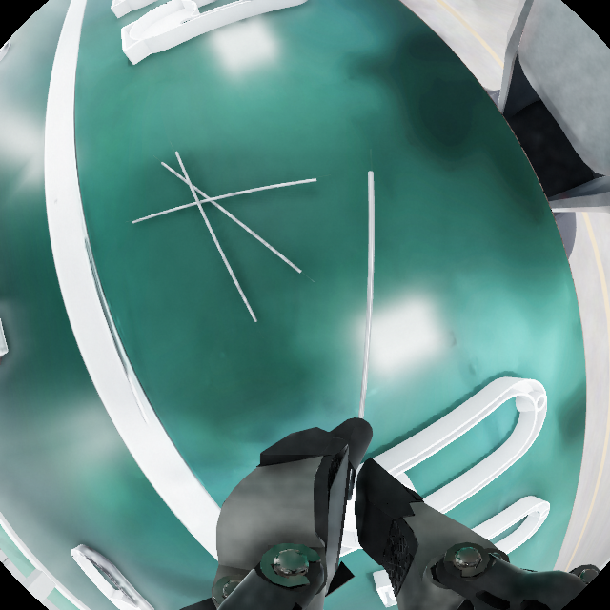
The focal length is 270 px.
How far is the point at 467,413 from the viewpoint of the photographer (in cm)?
12.7

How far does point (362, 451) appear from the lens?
2.34 inches

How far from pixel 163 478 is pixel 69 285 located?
139 mm

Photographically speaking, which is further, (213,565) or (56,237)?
(213,565)

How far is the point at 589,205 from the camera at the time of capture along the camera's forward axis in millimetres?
186

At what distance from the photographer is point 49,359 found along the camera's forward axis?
14.4cm

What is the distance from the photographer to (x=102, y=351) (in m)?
0.133

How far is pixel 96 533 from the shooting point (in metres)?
0.151

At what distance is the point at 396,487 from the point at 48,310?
238 mm

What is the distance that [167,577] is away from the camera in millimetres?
152

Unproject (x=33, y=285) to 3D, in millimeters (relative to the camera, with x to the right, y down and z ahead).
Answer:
(-216, -16, 142)

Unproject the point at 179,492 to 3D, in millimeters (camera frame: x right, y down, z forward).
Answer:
(-81, 122, 136)

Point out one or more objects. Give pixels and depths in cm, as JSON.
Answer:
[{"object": "white rail", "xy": [149, 445], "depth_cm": 13.5}, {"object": "rod", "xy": [371, 238], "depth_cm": 7.0}]

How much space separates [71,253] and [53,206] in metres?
0.047

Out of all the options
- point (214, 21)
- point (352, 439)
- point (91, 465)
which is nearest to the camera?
point (352, 439)

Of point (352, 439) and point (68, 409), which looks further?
point (68, 409)

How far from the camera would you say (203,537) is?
0.138 meters

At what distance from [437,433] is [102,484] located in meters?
0.253
